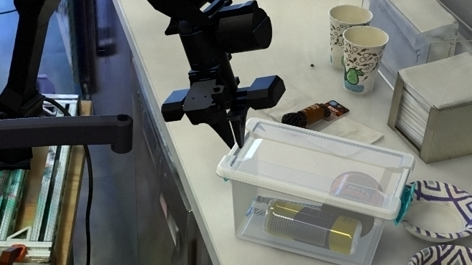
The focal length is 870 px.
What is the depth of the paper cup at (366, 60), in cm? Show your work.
True size ~ 13.4 cm
Edge pixels: (366, 25), (366, 94)
Size in the image = 94 - 25 = 69 px
Depth = focal length * true size / size in the image = 870 * 13.4 / 69 = 169.0 cm
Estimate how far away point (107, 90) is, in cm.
276.3
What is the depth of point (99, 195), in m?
2.89
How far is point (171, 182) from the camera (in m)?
1.62
